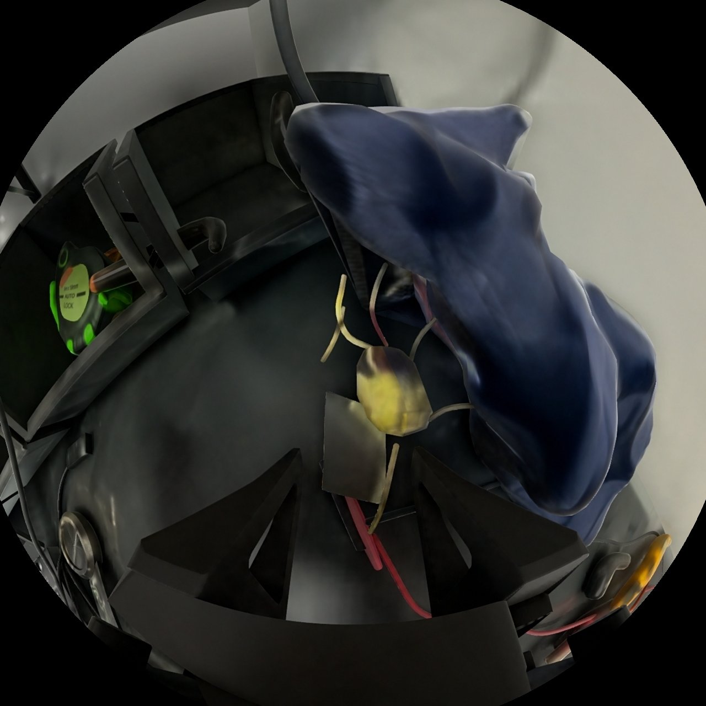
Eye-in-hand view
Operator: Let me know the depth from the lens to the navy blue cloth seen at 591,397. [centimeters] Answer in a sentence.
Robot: The estimated depth of the navy blue cloth seen at 591,397 from the camera is 4.7 centimeters.
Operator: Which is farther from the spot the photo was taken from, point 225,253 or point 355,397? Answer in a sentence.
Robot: Between point 355,397 and point 225,253, the one that lies farther from the camera is point 355,397.
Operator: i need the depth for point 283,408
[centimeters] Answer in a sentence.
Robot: Seen from the camera, point 283,408 lies at a depth of 13.8 centimeters.
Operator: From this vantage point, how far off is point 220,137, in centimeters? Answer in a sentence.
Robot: The z-distance from the camera to point 220,137 is 20.1 centimeters.
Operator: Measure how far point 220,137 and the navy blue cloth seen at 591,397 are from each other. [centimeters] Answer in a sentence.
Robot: The distance separating point 220,137 and the navy blue cloth seen at 591,397 is roughly 36.4 centimeters.
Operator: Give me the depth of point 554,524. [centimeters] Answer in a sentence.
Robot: The distance between the camera and point 554,524 comes out to 3.7 centimeters.
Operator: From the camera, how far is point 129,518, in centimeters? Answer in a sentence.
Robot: The distance from the camera to point 129,518 is 10.3 centimeters.
